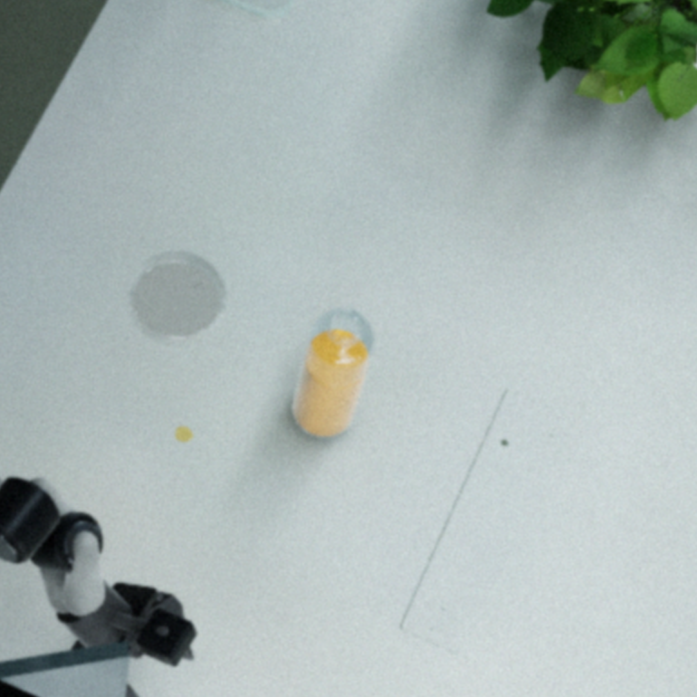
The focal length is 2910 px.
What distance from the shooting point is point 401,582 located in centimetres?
297.6

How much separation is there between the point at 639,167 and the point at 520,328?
0.25 meters

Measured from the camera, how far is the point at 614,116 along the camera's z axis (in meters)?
3.25

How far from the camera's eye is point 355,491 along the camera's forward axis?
301.3 cm

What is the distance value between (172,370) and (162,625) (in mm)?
417

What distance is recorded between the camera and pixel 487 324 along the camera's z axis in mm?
3115

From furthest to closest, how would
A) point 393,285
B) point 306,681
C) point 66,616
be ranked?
1. point 393,285
2. point 306,681
3. point 66,616

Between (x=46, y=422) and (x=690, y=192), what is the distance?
30.05 inches

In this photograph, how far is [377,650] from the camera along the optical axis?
9.649 ft

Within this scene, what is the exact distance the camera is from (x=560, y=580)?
299.8 centimetres

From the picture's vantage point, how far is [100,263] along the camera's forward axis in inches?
121.71

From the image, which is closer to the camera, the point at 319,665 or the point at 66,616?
the point at 66,616

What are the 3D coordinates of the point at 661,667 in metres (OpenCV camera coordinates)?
(0.320, 0.325, 2.970)

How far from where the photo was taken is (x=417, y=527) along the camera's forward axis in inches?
118.28

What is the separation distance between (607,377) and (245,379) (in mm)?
388

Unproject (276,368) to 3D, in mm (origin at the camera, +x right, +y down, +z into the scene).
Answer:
(-76, 21, 3063)

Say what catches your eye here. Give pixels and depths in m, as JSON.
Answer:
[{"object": "clear petri dish", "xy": [183, 315], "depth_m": 3.051}, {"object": "green plant", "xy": [629, 8], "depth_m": 3.042}]

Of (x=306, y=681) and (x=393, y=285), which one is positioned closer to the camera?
(x=306, y=681)
